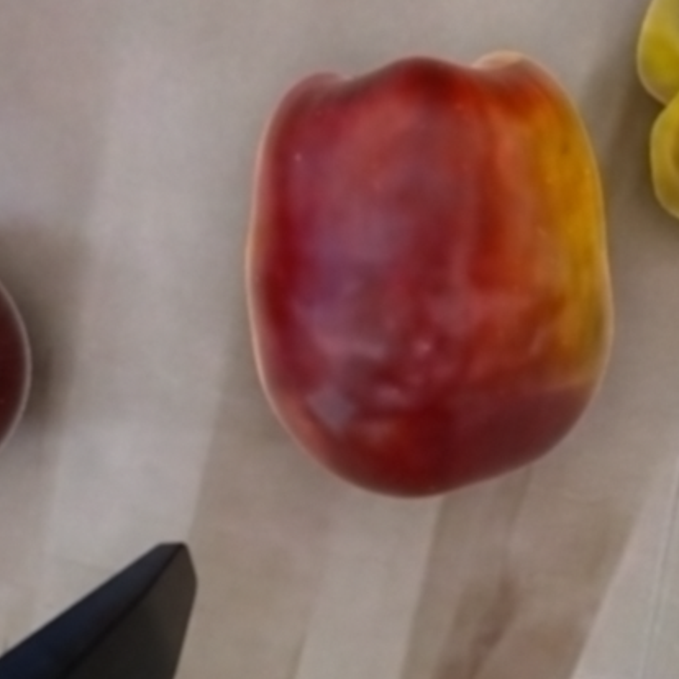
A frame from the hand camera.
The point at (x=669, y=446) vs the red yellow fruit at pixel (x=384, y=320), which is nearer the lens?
red yellow fruit at pixel (x=384, y=320)
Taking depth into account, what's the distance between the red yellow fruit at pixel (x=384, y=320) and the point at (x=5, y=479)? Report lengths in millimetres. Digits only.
151
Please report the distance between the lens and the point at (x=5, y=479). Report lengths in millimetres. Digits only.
192
